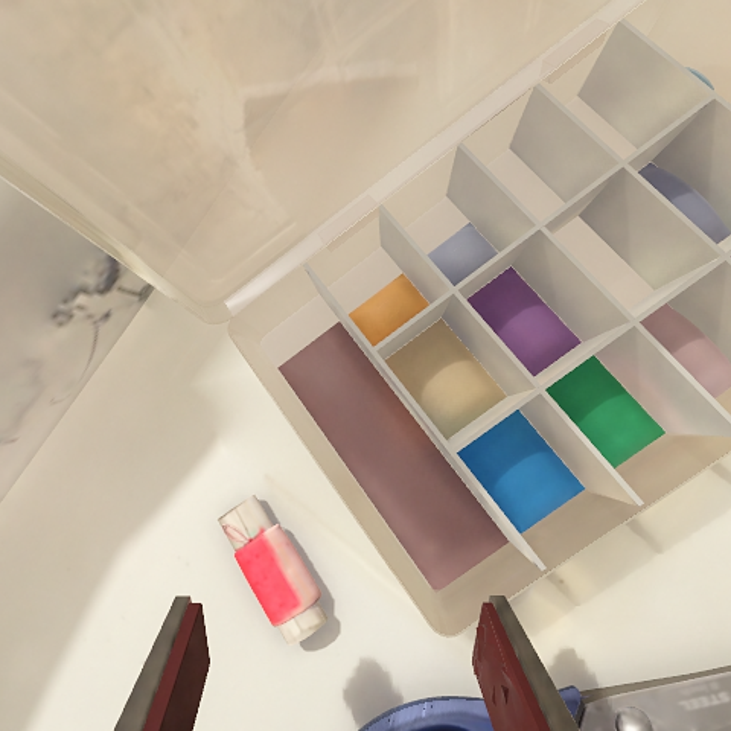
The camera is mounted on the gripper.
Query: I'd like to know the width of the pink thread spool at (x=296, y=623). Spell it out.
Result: Twenty-one millimetres
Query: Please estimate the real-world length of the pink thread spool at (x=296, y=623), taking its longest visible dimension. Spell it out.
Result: Fifty-one millimetres
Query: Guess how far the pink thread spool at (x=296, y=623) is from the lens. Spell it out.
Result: One hundred thirty-six millimetres
